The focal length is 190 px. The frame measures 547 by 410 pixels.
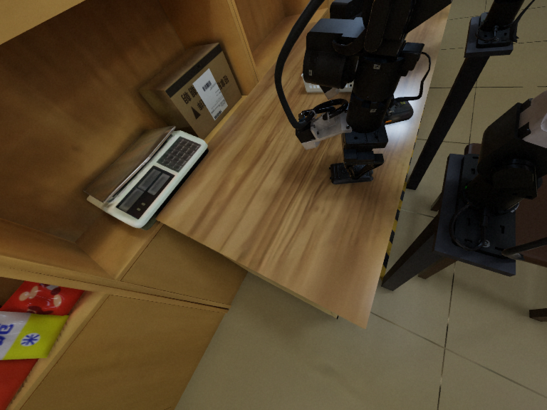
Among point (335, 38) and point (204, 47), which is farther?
point (204, 47)

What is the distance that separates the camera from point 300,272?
1.176ft

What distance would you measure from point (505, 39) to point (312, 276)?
2.663ft

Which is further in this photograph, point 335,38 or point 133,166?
point 133,166

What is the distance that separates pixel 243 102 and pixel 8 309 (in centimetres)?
87.3

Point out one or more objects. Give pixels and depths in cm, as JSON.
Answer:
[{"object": "weighing scale", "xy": [103, 191], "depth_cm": 56.0}, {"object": "colourful snack bag", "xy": [18, 327], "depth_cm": 43.8}, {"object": "brown cardboard box", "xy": [189, 97], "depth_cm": 68.4}]

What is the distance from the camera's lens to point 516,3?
49.8cm

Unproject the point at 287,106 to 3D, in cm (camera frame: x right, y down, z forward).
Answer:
(2.0, -14.3, 28.1)

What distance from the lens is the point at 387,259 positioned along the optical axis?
3.299 ft

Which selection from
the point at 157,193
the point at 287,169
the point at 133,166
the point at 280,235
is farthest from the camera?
the point at 133,166

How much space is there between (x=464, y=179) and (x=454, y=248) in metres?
0.138

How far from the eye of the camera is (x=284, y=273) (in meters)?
0.366

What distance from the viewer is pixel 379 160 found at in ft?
1.046

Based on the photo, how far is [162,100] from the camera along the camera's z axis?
0.671m

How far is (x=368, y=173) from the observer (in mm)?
420

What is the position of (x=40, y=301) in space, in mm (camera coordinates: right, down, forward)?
(-578, 240, 480)

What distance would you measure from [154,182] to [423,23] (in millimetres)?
1064

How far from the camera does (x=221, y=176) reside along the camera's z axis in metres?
0.562
